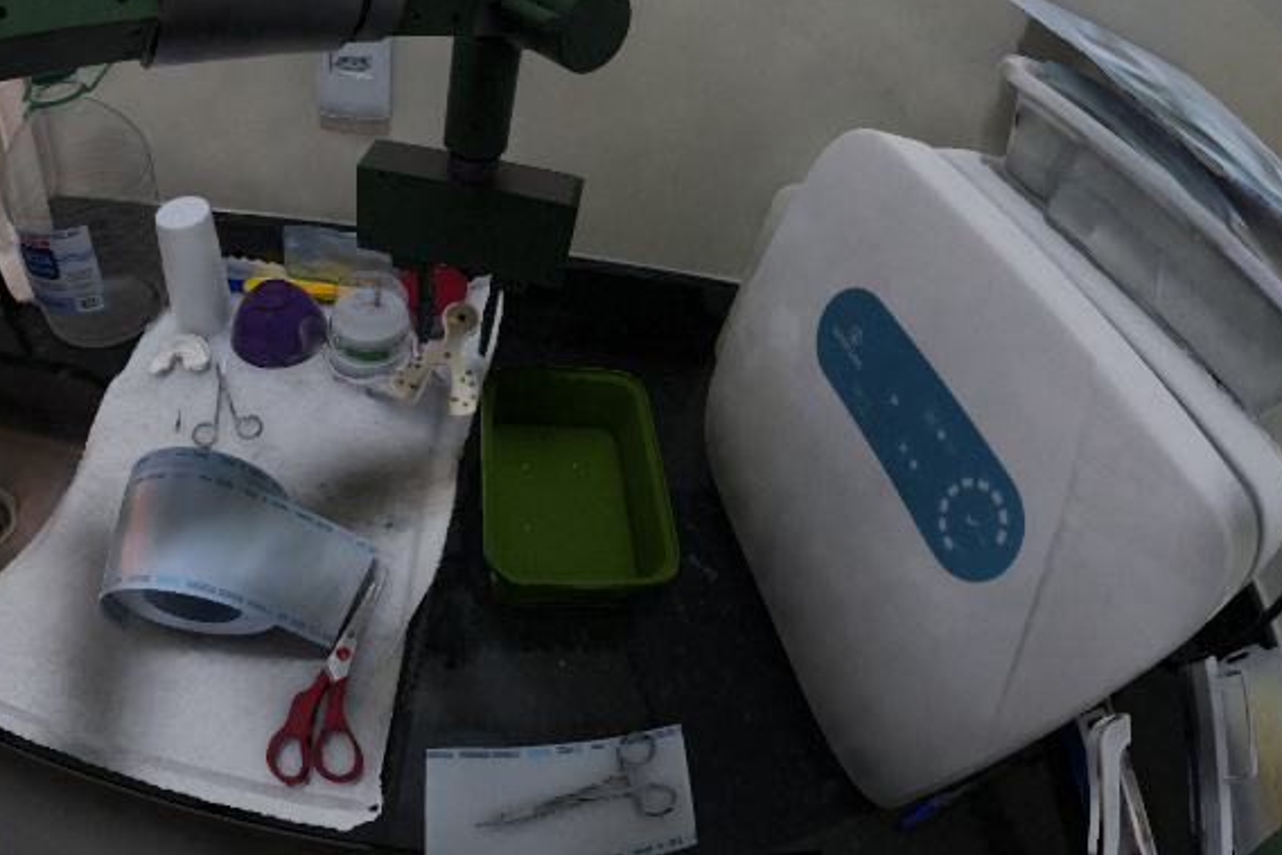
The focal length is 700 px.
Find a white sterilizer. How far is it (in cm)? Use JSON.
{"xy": [1046, 553], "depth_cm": 27.3}
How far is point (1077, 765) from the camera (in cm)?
45.3
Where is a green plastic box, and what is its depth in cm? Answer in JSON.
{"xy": [551, 443], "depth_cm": 66.6}
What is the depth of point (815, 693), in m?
0.44
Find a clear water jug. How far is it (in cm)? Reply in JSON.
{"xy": [64, 231], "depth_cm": 54.8}
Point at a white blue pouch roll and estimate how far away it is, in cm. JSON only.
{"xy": [242, 553], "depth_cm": 42.8}
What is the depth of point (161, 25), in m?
0.21
